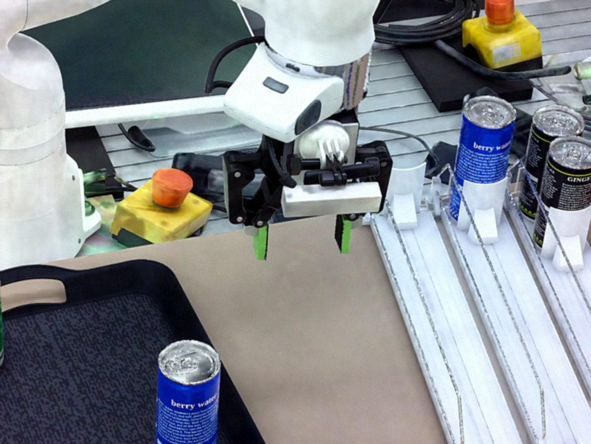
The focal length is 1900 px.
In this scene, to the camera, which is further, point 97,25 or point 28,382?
point 97,25

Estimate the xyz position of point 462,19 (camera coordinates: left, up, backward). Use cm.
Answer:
(-21.5, 26.2, -246.3)

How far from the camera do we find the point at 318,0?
1.443 metres

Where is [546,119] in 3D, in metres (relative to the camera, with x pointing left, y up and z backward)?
(-0.251, 0.102, -1.905)

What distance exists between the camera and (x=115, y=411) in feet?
5.628

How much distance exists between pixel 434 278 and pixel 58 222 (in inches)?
16.77

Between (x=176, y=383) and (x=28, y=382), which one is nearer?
(x=176, y=383)

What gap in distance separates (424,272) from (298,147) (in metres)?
0.401

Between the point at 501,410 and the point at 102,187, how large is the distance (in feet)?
1.941

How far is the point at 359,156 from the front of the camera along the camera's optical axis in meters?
1.596

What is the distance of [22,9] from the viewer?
1847mm

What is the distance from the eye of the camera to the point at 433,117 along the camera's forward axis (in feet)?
7.697

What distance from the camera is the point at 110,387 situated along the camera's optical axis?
5.706 feet

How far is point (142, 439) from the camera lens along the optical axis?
5.546ft

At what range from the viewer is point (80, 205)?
206.6cm

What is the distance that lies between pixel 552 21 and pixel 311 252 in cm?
75.7

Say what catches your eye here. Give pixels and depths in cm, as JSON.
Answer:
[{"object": "blue water can", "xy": [492, 140], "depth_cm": 186.4}]

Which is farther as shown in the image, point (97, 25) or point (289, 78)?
point (97, 25)
